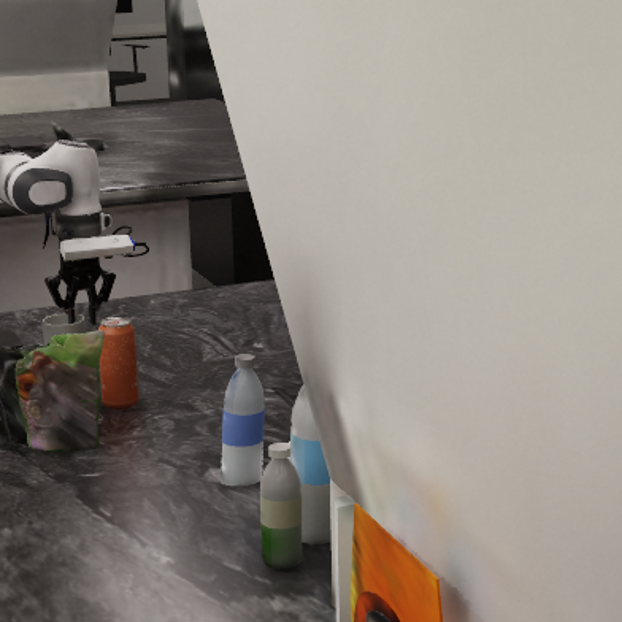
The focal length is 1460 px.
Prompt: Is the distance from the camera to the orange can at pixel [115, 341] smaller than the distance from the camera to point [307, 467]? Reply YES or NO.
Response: NO.

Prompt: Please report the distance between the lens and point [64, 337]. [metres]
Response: Point [64, 337] sits about 2.40 m away.

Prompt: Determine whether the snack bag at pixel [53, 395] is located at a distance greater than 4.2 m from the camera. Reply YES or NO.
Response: NO.

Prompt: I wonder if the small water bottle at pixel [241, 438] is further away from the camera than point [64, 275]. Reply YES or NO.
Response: NO.

